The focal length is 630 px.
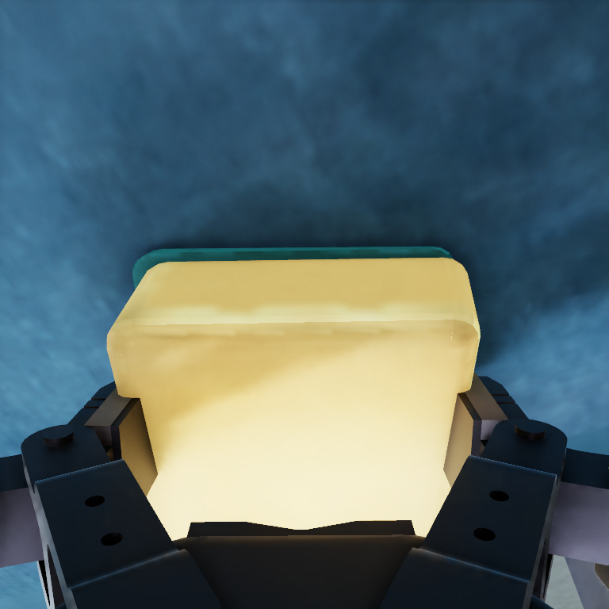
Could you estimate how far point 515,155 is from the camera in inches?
5.08

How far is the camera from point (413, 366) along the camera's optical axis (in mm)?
124

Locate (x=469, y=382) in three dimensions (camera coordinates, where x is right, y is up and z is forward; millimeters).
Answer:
(34, -16, 128)

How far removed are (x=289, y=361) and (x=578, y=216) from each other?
71 millimetres

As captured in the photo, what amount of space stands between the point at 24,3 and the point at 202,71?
0.108ft

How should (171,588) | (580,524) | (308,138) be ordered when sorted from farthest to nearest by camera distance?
(308,138)
(580,524)
(171,588)

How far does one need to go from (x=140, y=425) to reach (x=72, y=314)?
0.040 m

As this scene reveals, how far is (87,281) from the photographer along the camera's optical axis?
0.481ft

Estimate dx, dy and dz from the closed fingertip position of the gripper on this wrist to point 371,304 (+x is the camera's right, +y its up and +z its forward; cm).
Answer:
(1.4, 2.2, -3.1)

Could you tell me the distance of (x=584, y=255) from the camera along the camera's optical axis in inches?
5.64

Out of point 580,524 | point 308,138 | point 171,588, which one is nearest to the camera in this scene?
point 171,588

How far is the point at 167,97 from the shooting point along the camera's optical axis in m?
0.122

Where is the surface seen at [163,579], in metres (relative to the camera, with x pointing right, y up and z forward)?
(-0.014, -0.028, 0.063)

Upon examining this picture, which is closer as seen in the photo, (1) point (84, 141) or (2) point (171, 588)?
(2) point (171, 588)

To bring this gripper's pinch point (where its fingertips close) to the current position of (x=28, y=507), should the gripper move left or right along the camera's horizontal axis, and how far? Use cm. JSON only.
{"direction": "left", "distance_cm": 4.5}

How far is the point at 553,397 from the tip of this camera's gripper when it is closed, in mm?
70

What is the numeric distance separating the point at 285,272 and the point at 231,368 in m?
0.025

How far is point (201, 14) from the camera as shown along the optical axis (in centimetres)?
11.3

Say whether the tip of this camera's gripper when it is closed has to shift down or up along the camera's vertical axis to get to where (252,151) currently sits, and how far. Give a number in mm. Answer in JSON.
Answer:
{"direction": "up", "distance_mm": 54}

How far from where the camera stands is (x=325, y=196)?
13.4 cm

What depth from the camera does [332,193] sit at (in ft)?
0.439

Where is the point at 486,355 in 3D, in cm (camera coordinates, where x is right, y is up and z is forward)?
(4.6, -1.3, 16.1)

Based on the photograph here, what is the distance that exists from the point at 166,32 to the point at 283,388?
71 mm

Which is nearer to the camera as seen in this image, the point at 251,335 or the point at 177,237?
the point at 251,335

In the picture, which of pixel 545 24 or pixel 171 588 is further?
pixel 545 24

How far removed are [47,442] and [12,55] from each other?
0.235 ft

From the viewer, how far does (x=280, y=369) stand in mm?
123
